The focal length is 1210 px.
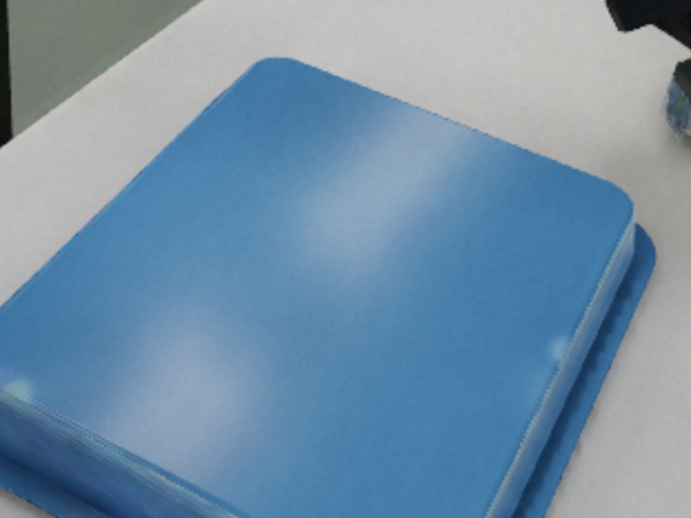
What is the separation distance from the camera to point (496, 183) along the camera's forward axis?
2.166 feet

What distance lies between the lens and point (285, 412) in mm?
520

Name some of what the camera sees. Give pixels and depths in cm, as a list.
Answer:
- blue box (252,294): 56.9 cm

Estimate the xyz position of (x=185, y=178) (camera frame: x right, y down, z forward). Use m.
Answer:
(-0.083, -0.041, 0.622)

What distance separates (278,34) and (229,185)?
0.22 meters

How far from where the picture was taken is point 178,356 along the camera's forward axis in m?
0.53

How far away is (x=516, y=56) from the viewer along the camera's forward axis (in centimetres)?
82.9

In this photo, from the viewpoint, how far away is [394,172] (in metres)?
0.65

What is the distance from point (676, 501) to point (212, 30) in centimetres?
42.3

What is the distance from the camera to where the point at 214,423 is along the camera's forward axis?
50.9 cm

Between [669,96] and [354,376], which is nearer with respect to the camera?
[354,376]

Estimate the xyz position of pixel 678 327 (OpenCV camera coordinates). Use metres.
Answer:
(0.171, 0.035, 0.652)

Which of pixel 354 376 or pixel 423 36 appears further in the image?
pixel 423 36

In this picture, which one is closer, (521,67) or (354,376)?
(354,376)

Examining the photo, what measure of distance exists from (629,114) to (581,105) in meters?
0.03

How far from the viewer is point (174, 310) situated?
0.55 meters

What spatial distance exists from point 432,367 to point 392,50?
0.32m

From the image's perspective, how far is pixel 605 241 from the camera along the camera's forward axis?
63.9 cm
